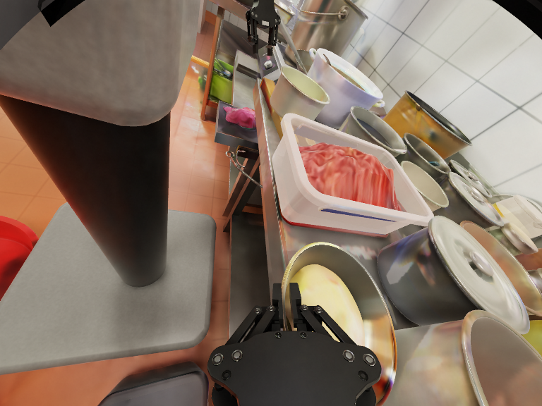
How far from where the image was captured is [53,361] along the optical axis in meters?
0.448

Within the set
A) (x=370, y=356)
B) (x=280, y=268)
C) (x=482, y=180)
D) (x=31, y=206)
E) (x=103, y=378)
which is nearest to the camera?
(x=370, y=356)

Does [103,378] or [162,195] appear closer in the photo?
[162,195]

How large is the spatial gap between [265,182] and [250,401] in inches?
11.14

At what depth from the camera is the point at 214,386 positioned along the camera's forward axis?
0.105 metres

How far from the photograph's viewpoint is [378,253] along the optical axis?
1.049 ft

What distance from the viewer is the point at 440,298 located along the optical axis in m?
0.221

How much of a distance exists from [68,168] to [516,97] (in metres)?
0.911

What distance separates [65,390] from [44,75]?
3.169 feet

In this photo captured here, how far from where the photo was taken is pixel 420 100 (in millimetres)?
610

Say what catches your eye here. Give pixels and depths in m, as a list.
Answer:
- lidded pot (414, 256): 0.248 m
- pink cloth (233, 115): 0.696 m
- long steel ladle (281, 26): 0.610 m

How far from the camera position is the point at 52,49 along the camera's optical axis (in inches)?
3.53

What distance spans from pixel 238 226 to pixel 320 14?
102.0cm

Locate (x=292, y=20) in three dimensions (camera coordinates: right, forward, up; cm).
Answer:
(16.6, 143.9, 141.0)

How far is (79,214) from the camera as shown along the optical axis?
0.260 meters

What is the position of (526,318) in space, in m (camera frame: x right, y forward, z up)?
(0.292, 0.214, -0.133)

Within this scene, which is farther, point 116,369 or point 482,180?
point 116,369

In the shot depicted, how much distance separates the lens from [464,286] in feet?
0.638
